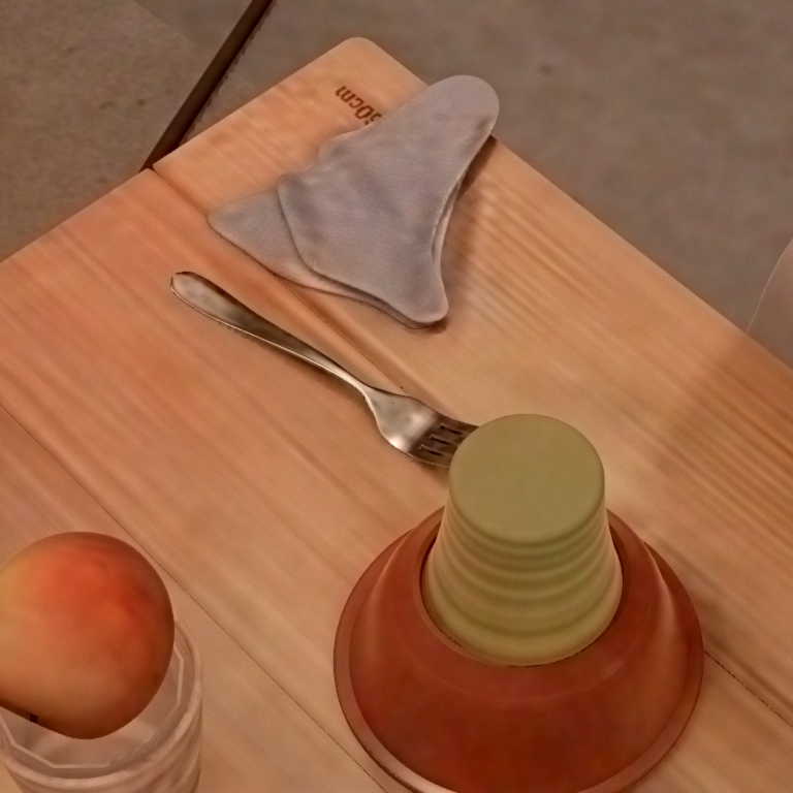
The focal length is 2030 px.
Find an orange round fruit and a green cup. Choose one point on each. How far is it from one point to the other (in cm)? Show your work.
Orange round fruit: pixel (99, 616), depth ~ 70.4 cm
Green cup: pixel (516, 494), depth ~ 77.5 cm
Gap in the image plane ~ 15.0 cm
Depth gap = 77.5 - 70.4 = 7.1 cm
Distance = sqrt(gap in the image plane**2 + depth gap**2) = sqrt(15.0**2 + 7.1**2) = 16.6 cm
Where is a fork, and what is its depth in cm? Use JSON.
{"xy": [195, 290], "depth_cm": 101.6}
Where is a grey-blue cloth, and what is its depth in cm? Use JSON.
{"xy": [344, 207], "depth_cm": 103.8}
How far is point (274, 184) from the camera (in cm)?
106.2
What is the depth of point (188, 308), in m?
1.012
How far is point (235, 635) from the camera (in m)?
0.905
